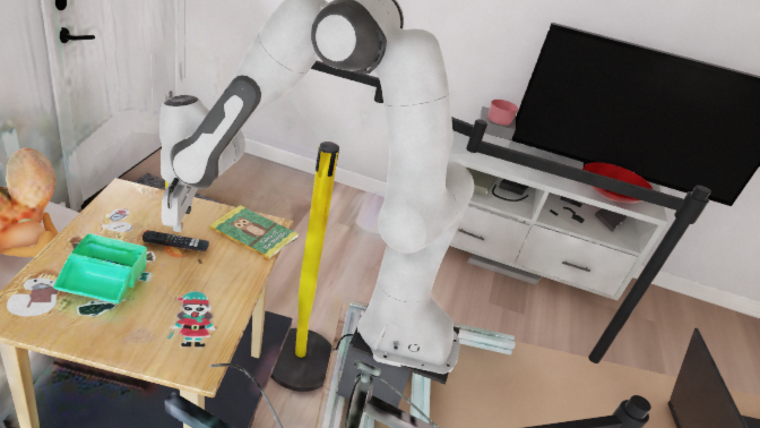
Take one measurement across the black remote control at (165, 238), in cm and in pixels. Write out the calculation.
True size ≈ 15.5 cm
Opposite edges: (142, 235), (207, 246)
Apparent size = √((207 − 142)² + (246 − 235)²) = 66 px
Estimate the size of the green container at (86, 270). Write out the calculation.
True size ≈ 14.9 cm
Opposite edges: (66, 259), (138, 276)
Apparent size = √((138 − 66)² + (276 − 259)²) = 74 px
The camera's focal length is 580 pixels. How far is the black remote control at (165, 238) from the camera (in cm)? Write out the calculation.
Depth = focal length × true size / apparent size = 580 × 15.5 / 66 = 136.2 cm
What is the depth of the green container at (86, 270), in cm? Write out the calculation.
Depth = focal length × true size / apparent size = 580 × 14.9 / 74 = 116.8 cm
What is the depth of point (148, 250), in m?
1.36
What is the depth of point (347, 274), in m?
2.93
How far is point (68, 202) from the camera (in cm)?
292.0
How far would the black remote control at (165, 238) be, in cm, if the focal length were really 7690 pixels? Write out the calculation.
Depth = focal length × true size / apparent size = 7690 × 15.5 / 66 = 1806.0 cm
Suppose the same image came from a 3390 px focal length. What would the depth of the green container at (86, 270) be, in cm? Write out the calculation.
Depth = focal length × true size / apparent size = 3390 × 14.9 / 74 = 682.6 cm
